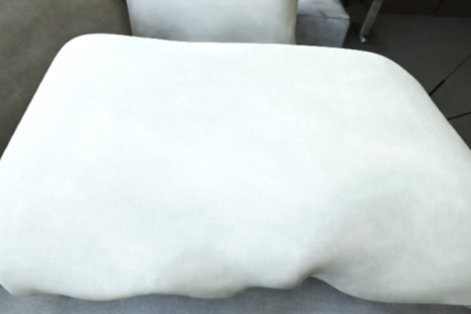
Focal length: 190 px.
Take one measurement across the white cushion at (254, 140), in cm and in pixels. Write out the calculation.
Real size ≈ 20.7 cm
Edge pixels: (251, 287), (257, 43)
Size in the image = √((257 − 251)² + (287 − 43)²) = 244 px
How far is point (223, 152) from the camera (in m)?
0.131
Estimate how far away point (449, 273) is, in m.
0.118
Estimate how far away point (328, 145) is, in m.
0.130
